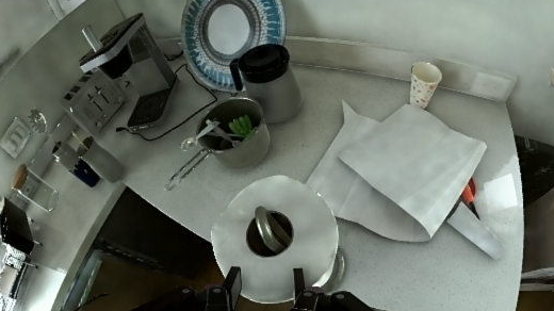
The left-right offset of the white sheets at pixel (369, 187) with respect to the end effector is 19.4 centimeters right.
Only counting the approach direction, the white sheets are forward of the fingertip plane by 31.0 centimeters.
From the end effector fingertips to pixel (364, 229) it is 33.7 centimeters.
Pointing the fingers straight at pixel (302, 167) calls for a shift of 5.7 centimeters right and 7.2 centimeters up.
The forward offset of pixel (302, 167) from the gripper's fingertips along the approach axis is 39.1 centimeters.
